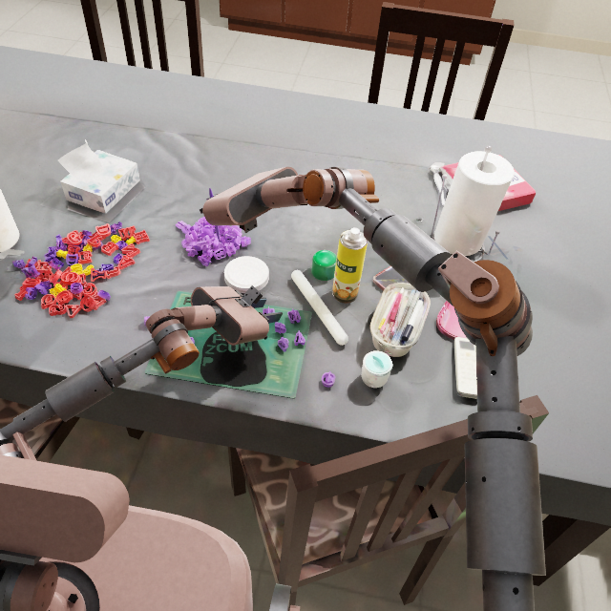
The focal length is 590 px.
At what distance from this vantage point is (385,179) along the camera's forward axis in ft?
5.31

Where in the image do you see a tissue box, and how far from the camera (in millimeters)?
[113, 177], 1472 millimeters

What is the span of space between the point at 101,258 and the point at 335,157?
2.303ft

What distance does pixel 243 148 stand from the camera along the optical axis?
1673 millimetres

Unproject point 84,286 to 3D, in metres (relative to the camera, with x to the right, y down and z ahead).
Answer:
(-0.482, -0.041, 1.296)

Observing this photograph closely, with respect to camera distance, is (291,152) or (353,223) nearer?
(353,223)

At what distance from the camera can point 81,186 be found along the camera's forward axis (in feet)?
4.72

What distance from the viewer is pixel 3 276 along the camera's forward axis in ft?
4.32

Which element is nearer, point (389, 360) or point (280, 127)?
point (389, 360)

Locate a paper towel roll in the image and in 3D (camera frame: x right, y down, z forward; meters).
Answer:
(472,208), at (0.367, -0.213, 1.310)

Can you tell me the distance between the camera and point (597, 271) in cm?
142.9

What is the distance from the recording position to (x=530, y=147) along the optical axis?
69.05 inches

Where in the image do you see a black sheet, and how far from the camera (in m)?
(249, 362), 1.198 m

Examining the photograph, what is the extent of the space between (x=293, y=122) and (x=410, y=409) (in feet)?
3.27

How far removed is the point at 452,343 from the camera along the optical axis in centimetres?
126.3

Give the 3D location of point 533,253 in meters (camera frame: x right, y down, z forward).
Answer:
(0.558, -0.128, 1.458)

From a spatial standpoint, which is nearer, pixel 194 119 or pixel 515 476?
pixel 515 476

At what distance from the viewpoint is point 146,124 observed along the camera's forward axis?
172.2 cm

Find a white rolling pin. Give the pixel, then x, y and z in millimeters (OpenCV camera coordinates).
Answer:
[300,282], at (-12, -52, 1321)

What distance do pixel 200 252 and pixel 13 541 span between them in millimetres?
1068

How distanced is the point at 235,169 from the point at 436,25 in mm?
738

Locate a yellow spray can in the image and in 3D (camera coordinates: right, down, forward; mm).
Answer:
[349,280], at (94, -54, 1261)
